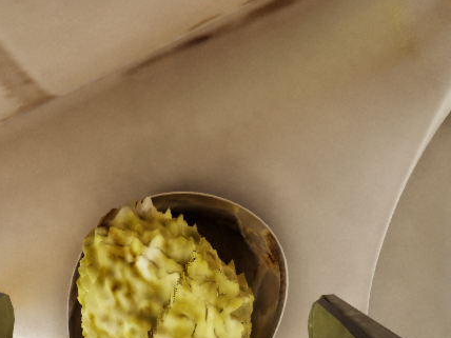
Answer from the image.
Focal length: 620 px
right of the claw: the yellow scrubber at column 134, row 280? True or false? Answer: False.
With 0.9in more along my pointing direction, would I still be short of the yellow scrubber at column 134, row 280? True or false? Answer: True.
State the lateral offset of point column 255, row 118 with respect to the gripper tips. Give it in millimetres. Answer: Right by 38mm.
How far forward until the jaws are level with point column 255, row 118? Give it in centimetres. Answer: 12.3cm.
